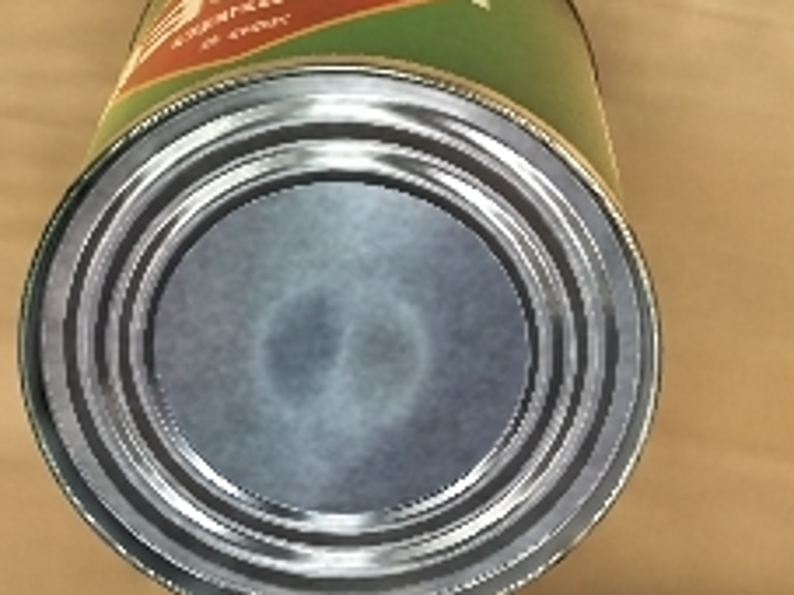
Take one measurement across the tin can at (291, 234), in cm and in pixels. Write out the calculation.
True size ≈ 6.5 cm
Endpoints: (91, 144), (657, 400)
Size in the image = sqrt((657 - 91)^2 + (400 - 144)^2) = 621 px
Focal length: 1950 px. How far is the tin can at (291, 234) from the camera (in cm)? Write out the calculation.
Distance = focal length * true size / size in the image = 1950 * 6.5 / 621 = 20.4 cm
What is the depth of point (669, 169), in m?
0.277
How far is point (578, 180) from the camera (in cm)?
19.8
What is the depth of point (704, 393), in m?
0.290
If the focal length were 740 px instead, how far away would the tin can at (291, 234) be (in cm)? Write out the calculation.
Distance = focal length * true size / size in the image = 740 * 6.5 / 621 = 7.7 cm
